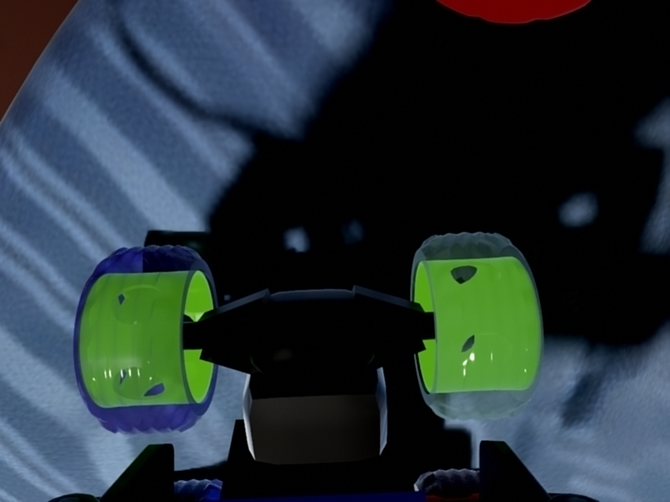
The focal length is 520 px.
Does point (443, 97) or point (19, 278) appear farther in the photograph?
point (19, 278)

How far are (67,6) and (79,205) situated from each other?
498 mm

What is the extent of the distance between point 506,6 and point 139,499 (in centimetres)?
17.6

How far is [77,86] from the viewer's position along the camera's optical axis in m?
0.206

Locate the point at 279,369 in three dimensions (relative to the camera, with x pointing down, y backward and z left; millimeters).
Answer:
(40, -174, 19)

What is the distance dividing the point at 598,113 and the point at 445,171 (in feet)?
0.185

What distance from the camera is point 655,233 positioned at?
208 millimetres

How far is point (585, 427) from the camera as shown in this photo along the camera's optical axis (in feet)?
0.697

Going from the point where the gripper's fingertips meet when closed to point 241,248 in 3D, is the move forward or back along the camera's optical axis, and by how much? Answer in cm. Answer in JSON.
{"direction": "forward", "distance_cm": 4.7}

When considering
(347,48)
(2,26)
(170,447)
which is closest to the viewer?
(170,447)

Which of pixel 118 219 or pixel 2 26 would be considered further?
pixel 2 26

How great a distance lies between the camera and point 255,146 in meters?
0.198

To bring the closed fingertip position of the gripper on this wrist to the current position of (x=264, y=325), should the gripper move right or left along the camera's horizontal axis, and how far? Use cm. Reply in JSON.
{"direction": "left", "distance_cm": 2.1}

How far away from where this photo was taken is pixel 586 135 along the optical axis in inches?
7.42

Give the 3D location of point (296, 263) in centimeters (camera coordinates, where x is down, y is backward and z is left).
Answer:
(0.5, -21.1, 1.6)

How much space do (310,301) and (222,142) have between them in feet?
0.235

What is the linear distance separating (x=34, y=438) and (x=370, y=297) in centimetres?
16.3

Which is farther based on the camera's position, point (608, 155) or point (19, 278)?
point (19, 278)

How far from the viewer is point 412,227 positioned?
211 mm

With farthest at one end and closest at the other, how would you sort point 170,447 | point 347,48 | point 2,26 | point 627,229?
point 2,26 > point 627,229 > point 347,48 > point 170,447

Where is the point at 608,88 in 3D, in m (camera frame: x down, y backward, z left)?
(-0.057, -0.181, -0.096)

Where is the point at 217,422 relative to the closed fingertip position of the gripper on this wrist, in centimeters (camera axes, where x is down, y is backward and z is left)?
(1.3, -6.9, 5.0)

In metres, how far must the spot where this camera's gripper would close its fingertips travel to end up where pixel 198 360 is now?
0.071

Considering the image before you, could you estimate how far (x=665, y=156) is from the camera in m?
0.192

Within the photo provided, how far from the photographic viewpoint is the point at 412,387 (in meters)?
0.217

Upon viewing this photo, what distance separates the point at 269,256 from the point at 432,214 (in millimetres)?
68

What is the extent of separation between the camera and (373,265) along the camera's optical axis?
0.701ft
